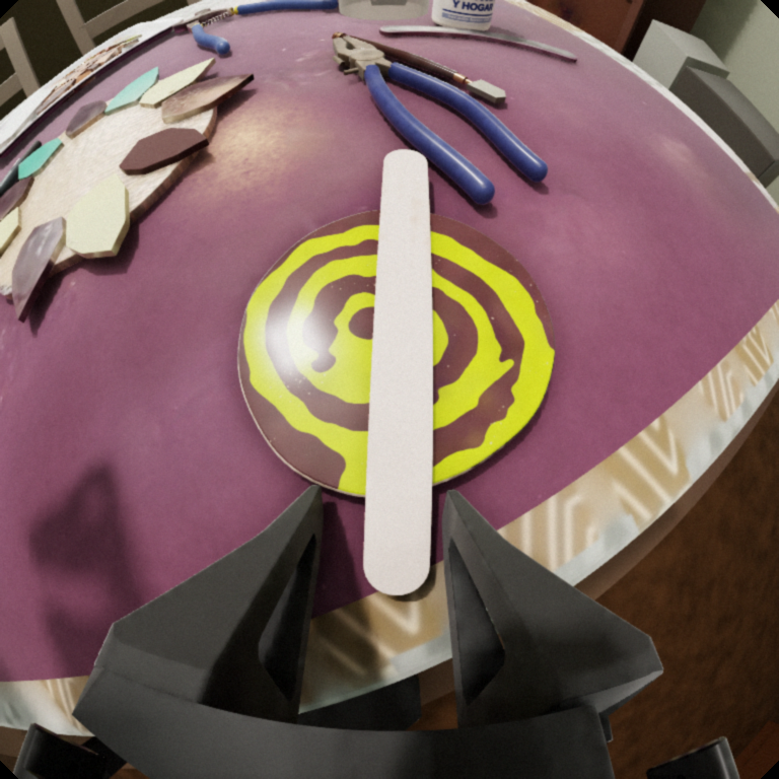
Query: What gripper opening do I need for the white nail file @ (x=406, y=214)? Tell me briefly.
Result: The width of the white nail file @ (x=406, y=214) is 1.9 centimetres.
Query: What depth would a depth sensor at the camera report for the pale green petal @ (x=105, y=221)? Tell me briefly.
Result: The pale green petal @ (x=105, y=221) is at a depth of 13.4 centimetres.
